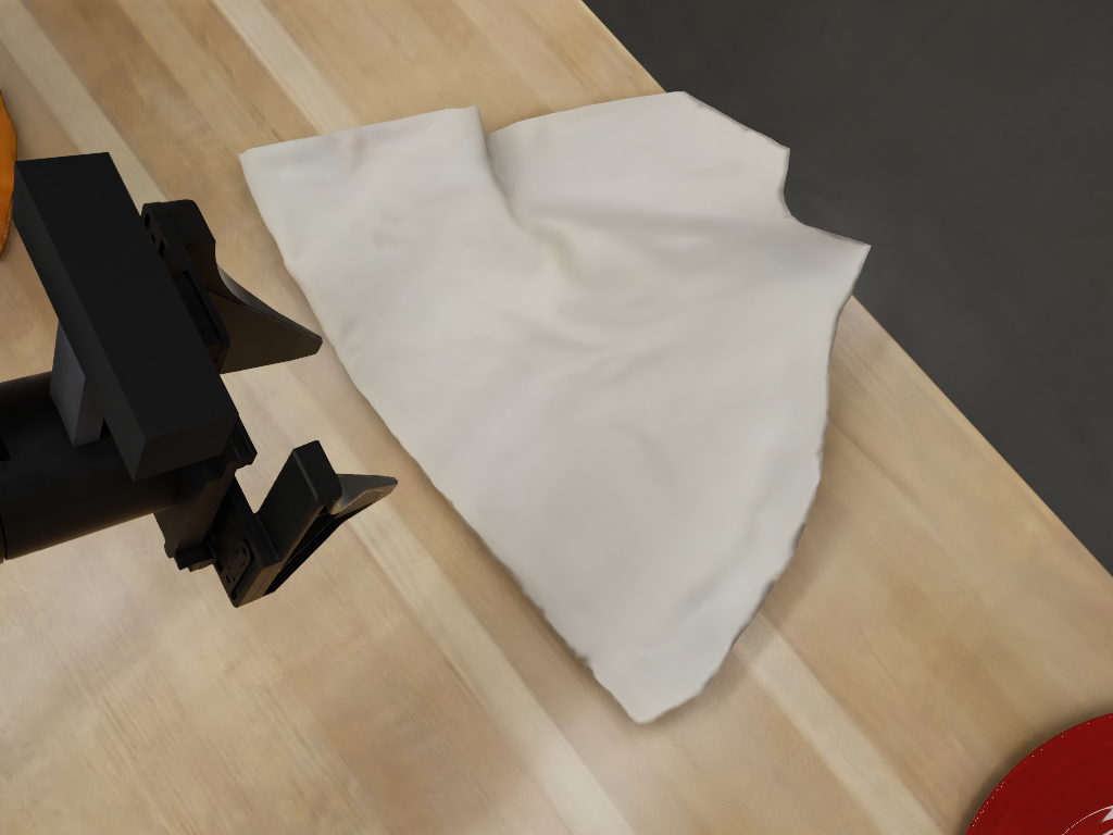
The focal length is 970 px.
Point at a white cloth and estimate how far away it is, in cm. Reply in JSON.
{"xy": [650, 364], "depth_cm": 54.5}
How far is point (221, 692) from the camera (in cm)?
55.0
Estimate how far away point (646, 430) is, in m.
0.536
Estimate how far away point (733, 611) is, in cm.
52.0
